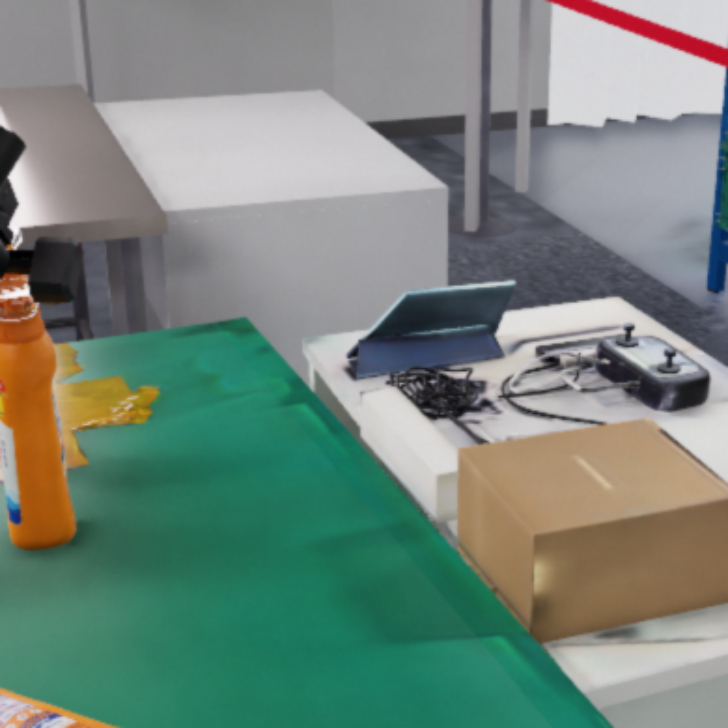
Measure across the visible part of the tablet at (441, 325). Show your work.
Actual span ≈ 21.6 cm
Opposite edges: (360, 338), (501, 317)
Span in the image = √((501 − 360)² + (338 − 317)²) = 143 px
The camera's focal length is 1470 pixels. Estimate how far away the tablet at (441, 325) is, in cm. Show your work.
Depth = focal length × actual span / span in the image = 1470 × 21.6 / 143 = 222.0 cm
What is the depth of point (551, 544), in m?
1.460
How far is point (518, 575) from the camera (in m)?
1.505
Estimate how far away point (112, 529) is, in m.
1.668
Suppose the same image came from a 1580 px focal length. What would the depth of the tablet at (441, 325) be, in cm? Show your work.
Depth = focal length × actual span / span in the image = 1580 × 21.6 / 143 = 238.7 cm
